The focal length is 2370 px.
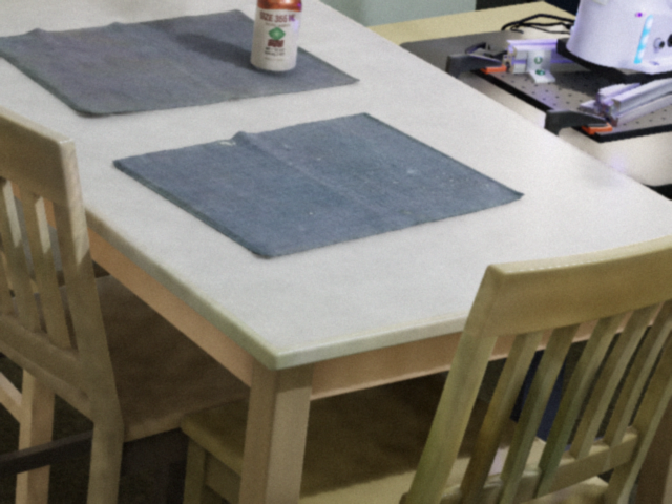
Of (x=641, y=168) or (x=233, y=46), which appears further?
(x=233, y=46)

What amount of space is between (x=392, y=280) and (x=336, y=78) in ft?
2.256

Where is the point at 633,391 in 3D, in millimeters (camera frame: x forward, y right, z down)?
(2873, 360, 168)

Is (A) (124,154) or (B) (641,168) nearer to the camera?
(A) (124,154)

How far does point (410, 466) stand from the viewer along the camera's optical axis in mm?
3051

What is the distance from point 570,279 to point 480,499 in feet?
1.135

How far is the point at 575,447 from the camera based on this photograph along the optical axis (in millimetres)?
2878

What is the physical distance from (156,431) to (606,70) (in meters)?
0.904

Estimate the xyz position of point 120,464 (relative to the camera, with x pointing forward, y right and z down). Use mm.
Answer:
(3073, -279, 275)

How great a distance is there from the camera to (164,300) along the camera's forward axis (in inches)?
113.51

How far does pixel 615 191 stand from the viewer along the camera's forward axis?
3174mm

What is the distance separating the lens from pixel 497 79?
356.4 centimetres

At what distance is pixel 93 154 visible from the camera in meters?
3.097

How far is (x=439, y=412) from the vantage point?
2680 millimetres

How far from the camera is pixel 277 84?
3406mm

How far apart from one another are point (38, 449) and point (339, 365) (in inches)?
34.95
